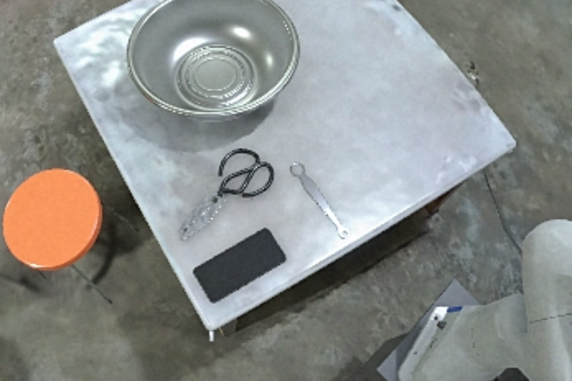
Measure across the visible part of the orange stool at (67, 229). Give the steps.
Physical span ≈ 22.5 cm
Edges: (52, 270), (87, 181)
Span in pixels = √((87 - 52)² + (270 - 181)²) = 96 px
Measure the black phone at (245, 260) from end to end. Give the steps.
Physical span ≈ 16.6 cm
Edges: (201, 287), (278, 242)
Span in pixels = √((278 - 201)² + (287 - 242)²) = 89 px
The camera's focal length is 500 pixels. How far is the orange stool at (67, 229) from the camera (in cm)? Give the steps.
Depth = focal length · physical span / span in pixels = 500 · 22.5 / 96 = 117.2 cm
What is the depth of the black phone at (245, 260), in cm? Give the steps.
Depth = focal length · physical span / span in pixels = 500 · 16.6 / 89 = 93.3 cm
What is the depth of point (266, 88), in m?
1.017
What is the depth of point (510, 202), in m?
1.423
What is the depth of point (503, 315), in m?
0.639
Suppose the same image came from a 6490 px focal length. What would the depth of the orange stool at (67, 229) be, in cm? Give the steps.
Depth = focal length · physical span / span in pixels = 6490 · 22.5 / 96 = 1521.1 cm
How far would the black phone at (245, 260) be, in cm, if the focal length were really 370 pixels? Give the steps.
Depth = focal length · physical span / span in pixels = 370 · 16.6 / 89 = 69.0 cm
